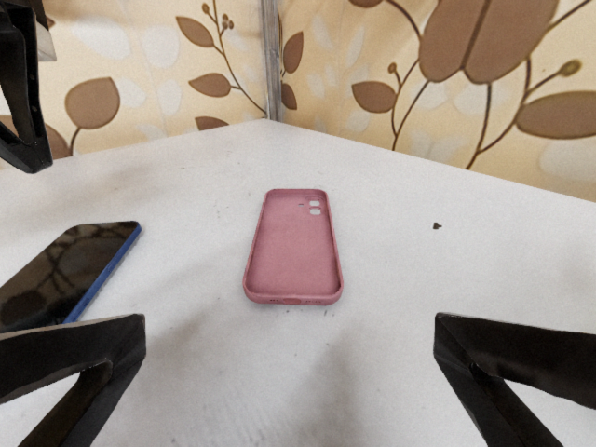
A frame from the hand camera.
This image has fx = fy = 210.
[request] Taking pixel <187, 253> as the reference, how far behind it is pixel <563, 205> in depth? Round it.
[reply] About 7 cm
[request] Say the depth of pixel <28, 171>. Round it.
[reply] About 11 cm
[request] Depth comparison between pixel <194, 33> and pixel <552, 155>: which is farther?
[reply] Pixel <194, 33>
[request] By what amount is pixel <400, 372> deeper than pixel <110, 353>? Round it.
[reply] About 7 cm
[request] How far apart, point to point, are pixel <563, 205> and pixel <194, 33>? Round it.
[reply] About 71 cm
